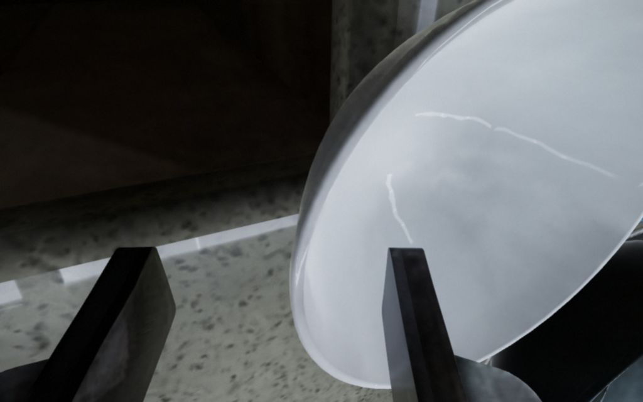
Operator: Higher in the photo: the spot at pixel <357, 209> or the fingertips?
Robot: In the photo, the spot at pixel <357, 209> appears higher than the fingertips.
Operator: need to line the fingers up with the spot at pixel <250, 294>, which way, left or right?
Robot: Confirmed: left.
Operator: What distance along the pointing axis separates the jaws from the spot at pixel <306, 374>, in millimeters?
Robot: Still 58 millimeters.
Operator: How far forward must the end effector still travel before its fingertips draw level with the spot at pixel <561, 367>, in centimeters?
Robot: 4.9 centimeters forward.
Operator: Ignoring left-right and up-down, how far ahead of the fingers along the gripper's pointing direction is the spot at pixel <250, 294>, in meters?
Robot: The spot at pixel <250, 294> is 0.049 meters ahead.
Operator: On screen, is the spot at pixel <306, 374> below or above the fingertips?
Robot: The spot at pixel <306, 374> appears below the fingertips in the camera image.
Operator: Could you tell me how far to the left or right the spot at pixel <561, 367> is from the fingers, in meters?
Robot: Just about 0.128 meters right.
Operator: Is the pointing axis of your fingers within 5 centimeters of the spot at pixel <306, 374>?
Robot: No.
